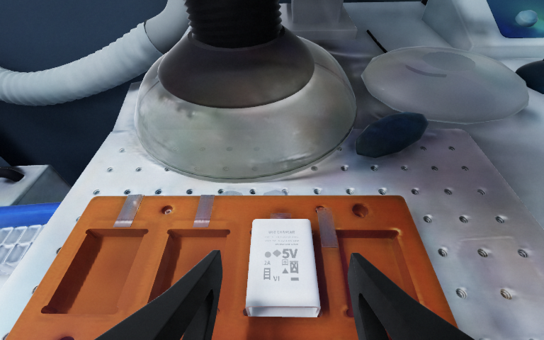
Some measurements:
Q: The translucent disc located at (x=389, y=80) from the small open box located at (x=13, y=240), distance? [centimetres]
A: Close to 65.1 cm.
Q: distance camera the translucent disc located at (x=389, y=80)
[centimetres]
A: Estimated at 27.5 cm.
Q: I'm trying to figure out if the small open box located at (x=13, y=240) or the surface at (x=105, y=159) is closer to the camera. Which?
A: The surface at (x=105, y=159), it seems.
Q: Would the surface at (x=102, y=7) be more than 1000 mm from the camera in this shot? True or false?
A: false
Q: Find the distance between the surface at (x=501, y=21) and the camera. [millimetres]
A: The surface at (x=501, y=21) sits about 369 mm away.
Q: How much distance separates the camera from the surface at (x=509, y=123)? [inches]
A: I'd estimate 10.5 in.
